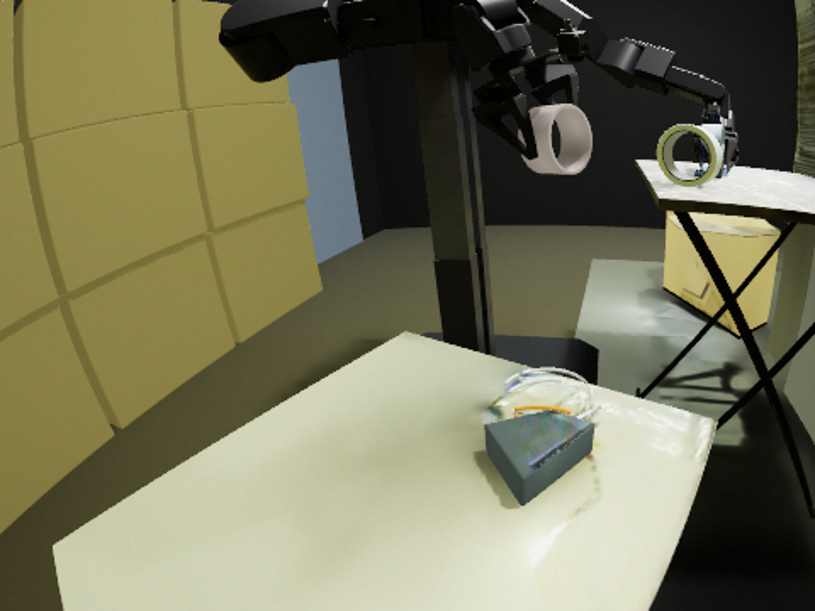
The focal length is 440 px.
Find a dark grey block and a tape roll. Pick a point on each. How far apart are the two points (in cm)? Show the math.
Dark grey block: pixel (542, 455), depth: about 29.6 cm
Tape roll: pixel (576, 128), depth: about 47.7 cm
Offset across the image: about 35.3 cm
Depth offset = 47.7 - 29.6 = 18.1 cm
Total distance = sqrt(offset across the image^2 + depth offset^2) = sqrt(35.3^2 + 18.1^2) = 39.7 cm
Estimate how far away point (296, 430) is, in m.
0.399
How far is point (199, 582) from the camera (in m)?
0.236
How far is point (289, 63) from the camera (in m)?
0.478
